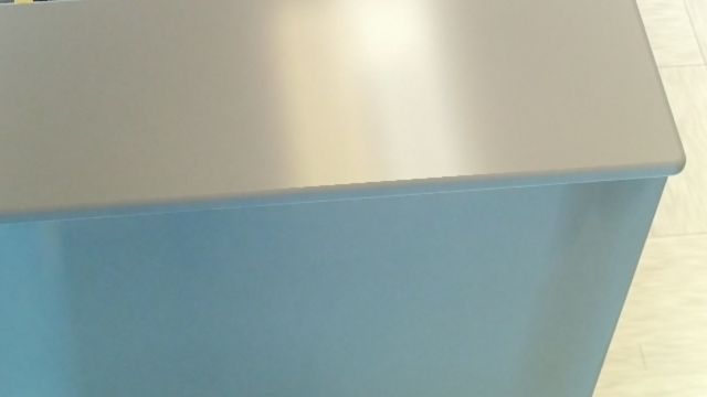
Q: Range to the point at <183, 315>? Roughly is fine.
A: 93 centimetres
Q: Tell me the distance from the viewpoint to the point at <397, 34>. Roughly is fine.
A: 92 centimetres
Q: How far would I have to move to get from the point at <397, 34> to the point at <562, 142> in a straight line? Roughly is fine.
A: 11 centimetres
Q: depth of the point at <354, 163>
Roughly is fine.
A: 86 centimetres
